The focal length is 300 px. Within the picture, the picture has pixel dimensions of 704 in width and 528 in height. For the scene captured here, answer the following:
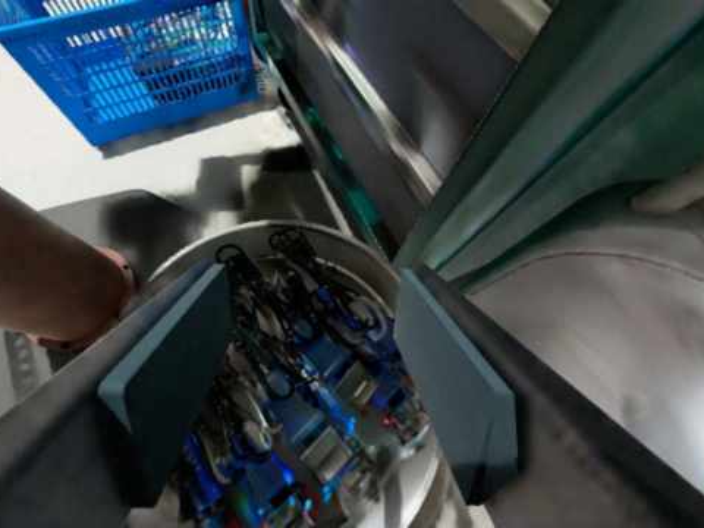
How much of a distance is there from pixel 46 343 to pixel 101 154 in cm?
47.7

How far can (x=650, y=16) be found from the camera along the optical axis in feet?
0.447

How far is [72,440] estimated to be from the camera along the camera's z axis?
0.090 ft

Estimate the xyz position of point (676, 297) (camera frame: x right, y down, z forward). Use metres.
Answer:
(0.210, 0.022, 0.224)

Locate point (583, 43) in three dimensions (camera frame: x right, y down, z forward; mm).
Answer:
(106, -103, 153)

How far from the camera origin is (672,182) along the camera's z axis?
23.8 cm

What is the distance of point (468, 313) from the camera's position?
0.054m

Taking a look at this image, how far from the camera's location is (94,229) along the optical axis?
0.588 metres

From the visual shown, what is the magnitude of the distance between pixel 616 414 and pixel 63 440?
1.141 ft

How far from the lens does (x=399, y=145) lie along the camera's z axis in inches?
12.92

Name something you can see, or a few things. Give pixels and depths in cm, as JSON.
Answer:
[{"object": "adapter", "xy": [335, 355], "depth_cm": 24.4}, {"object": "blue basket", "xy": [33, 37], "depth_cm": 47.8}]

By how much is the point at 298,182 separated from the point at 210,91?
34.0cm

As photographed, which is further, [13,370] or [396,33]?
[13,370]

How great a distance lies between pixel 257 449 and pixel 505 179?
0.898ft

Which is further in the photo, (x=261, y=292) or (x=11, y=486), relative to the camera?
(x=261, y=292)

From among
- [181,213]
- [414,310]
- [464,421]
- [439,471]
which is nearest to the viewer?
[464,421]

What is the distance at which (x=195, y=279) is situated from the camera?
60mm

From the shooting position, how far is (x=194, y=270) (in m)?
0.063
